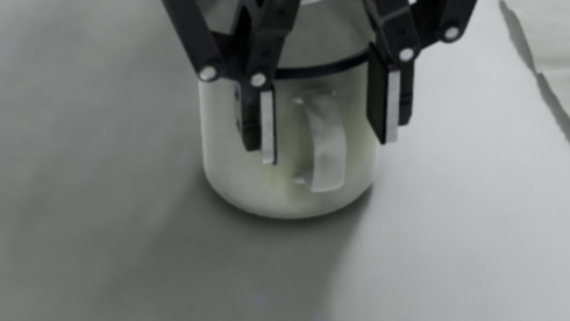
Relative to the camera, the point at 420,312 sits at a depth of 0.538 m.
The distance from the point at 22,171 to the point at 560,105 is 0.260 m.
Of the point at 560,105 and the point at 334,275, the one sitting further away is the point at 560,105.
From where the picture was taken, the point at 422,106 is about 0.652 m away.
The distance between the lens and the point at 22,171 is 0.614 m.
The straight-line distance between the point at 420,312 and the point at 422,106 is 0.144 m.
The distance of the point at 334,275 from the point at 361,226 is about 0.034 m.
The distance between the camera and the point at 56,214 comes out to 0.589 m.
